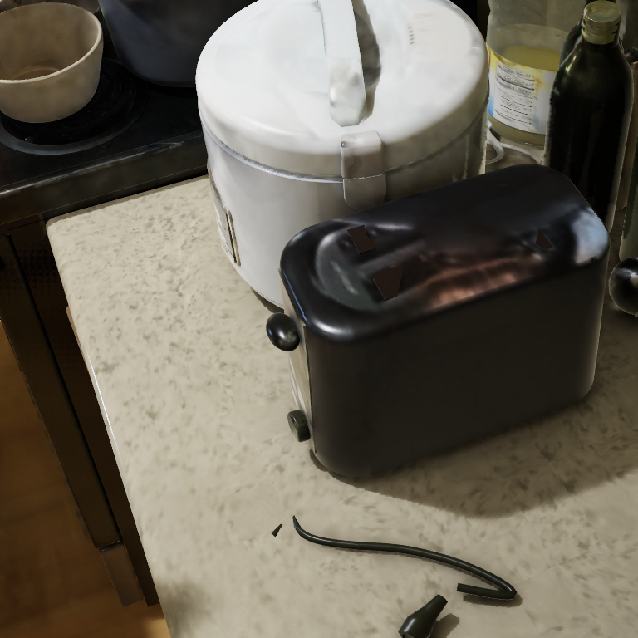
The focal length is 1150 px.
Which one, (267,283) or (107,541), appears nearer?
(267,283)

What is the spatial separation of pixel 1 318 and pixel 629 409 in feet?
2.391

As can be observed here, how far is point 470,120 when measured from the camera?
0.992 metres

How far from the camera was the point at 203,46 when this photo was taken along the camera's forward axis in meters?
1.274

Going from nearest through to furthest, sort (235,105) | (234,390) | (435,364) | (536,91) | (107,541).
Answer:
(435,364)
(235,105)
(234,390)
(536,91)
(107,541)

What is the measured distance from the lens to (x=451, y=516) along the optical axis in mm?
970

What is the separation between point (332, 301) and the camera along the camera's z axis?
0.885 metres

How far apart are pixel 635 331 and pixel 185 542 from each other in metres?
0.468

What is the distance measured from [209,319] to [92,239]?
0.186 m

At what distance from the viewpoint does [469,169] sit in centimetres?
102.9

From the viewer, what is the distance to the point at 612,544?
3.085 ft

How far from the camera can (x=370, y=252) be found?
0.918 metres

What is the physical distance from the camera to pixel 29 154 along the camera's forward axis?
128.3 centimetres

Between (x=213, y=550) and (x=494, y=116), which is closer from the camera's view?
(x=213, y=550)

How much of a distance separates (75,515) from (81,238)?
36.12 inches

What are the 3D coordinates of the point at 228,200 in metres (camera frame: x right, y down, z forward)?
(-0.084, -0.109, 1.059)

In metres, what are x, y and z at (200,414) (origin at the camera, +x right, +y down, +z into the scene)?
(-0.110, 0.089, 1.065)
